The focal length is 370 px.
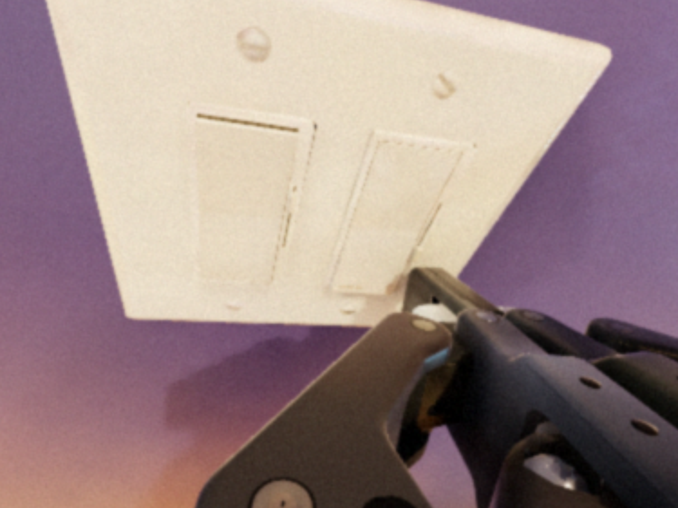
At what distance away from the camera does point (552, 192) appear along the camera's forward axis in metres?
0.13

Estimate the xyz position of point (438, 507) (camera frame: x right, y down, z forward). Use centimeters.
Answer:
(14.0, 36.1, 56.8)

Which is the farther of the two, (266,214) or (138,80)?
(266,214)

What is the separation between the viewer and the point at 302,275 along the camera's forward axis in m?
0.14

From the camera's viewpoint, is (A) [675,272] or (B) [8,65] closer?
(B) [8,65]

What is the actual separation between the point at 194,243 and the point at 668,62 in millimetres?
142

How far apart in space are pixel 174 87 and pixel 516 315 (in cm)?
9.5

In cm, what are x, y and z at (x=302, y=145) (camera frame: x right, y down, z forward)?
(-1.0, -2.9, 9.6)

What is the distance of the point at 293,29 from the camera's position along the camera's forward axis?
0.251 feet

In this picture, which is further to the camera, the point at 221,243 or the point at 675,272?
the point at 675,272

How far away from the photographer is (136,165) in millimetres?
96

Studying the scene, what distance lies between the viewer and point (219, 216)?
110 mm

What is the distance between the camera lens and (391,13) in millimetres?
77

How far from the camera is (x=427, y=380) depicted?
7.5cm

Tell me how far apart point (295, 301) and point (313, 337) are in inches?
1.56

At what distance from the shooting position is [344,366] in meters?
0.06

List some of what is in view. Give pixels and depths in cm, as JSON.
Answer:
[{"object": "light switch", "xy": [252, 169], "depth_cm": 9.7}]

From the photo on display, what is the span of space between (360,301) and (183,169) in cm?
8.6
